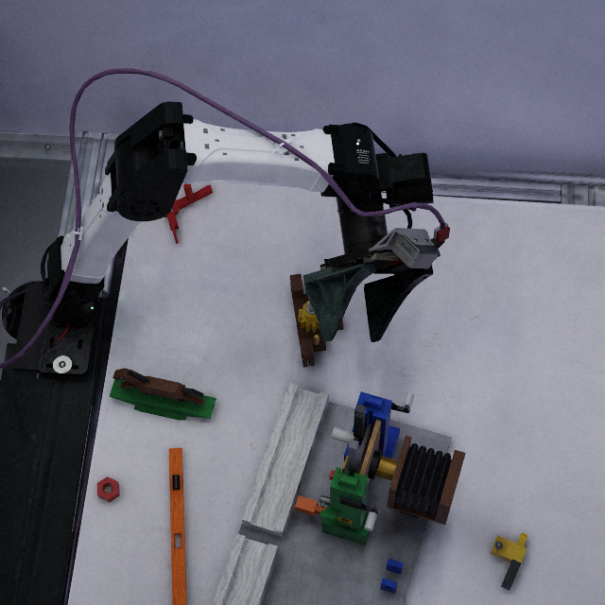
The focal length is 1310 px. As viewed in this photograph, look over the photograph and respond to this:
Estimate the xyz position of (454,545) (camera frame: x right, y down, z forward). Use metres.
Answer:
(0.199, 0.319, 1.713)

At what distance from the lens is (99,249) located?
1657 millimetres

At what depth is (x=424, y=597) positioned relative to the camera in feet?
5.526

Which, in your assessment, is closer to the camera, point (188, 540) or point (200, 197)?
point (188, 540)

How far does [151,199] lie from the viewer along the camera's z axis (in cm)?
151.6

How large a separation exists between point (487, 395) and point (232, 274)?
40.5cm

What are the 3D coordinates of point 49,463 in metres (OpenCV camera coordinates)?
(-0.343, 0.219, 1.774)

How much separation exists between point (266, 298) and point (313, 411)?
19.8cm

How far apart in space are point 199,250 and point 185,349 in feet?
0.515

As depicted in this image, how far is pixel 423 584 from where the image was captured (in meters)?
1.692

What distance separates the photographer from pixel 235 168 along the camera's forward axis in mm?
1512

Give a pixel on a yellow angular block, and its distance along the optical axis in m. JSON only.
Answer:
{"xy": [507, 547], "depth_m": 1.693}

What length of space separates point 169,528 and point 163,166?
0.524 metres

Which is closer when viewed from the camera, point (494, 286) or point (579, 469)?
point (579, 469)

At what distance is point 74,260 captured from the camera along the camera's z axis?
165.4 cm

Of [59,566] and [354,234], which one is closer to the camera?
[354,234]

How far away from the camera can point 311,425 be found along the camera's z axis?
1.752 meters

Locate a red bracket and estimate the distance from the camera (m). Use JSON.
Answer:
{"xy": [172, 218], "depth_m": 1.917}

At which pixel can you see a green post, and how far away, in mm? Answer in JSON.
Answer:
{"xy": [342, 487], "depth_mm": 1544}

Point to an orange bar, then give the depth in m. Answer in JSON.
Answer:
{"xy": [177, 465], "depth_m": 1.762}

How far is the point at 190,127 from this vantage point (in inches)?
58.83
